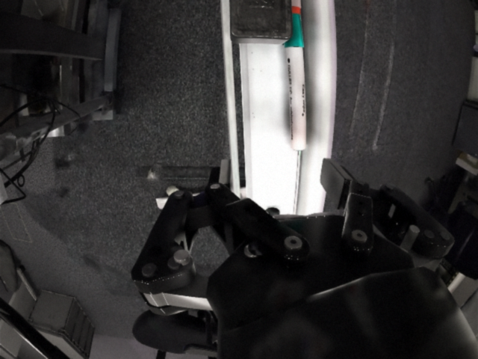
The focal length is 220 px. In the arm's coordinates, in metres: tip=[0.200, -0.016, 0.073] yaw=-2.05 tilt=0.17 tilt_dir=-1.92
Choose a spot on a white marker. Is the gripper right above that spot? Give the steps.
White marker: pixel (299, 95)
Spot straight below the gripper: (255, 140)
Error right in the picture ~ 0.041 m
Error up in the picture ~ 0.048 m
Picture right, in the arm's axes = (cos(yaw), sin(yaw)) = (cos(-2.05), sin(-2.05)) = (-0.461, -0.887)
Picture up, in the arm's axes = (-sin(yaw), cos(yaw)) = (0.887, -0.461)
Move = error right * picture right + error up * picture up = 0.041 * (-0.461, -0.887) + 0.048 * (0.887, -0.461) = (0.024, -0.058) m
Target = tip + move = (0.200, -0.016) + (0.024, -0.058) = (0.224, -0.074) m
Length of the move = sqrt(0.024**2 + (-0.058)**2) = 0.063 m
Lined up (within 0.02 m)? 0.063 >= 0.02, so no
